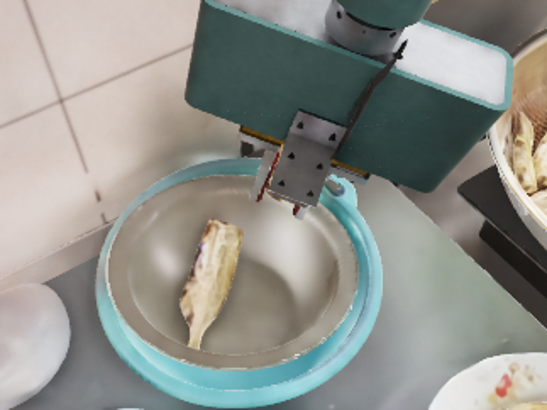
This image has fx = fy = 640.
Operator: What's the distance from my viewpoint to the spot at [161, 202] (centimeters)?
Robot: 53.2
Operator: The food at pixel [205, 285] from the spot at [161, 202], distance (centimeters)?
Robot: 7.9
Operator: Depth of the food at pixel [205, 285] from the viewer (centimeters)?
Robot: 51.7
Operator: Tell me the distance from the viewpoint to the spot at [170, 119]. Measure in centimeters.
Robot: 55.4
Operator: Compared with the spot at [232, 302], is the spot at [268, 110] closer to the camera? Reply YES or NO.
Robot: YES
